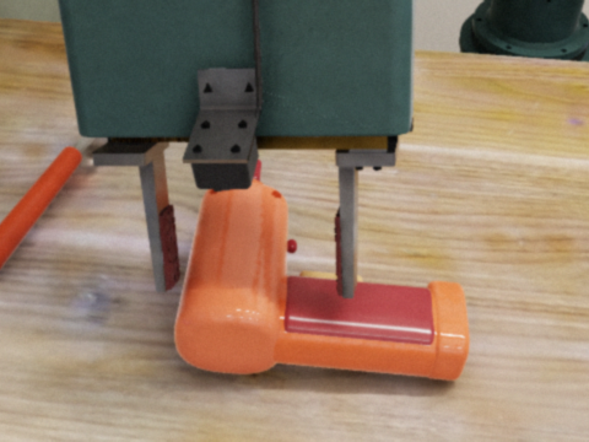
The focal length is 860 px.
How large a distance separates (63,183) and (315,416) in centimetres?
22.2

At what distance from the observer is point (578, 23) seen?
1.012m

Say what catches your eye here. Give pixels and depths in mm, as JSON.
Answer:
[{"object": "orange toy drill", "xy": [228, 324], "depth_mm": 414}]

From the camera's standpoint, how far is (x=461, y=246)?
0.512 m

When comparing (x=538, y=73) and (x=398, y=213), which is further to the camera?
(x=538, y=73)

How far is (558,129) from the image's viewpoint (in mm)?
584

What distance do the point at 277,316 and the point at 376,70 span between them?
0.133 m

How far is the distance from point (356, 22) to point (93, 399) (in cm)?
23.0

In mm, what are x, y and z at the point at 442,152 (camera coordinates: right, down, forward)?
(97, -45, 567)

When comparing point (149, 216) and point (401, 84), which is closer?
point (401, 84)

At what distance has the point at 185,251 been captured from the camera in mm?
507

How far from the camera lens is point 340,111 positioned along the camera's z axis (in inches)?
14.43

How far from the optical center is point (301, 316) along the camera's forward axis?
425 millimetres

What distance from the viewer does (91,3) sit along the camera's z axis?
0.368 meters

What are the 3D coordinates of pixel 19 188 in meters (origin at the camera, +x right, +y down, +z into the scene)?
(-0.174, -0.021, 0.542)

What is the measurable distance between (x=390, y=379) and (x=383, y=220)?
0.372 feet

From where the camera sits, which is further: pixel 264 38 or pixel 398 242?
pixel 398 242

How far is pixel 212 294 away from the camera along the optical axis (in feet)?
1.379
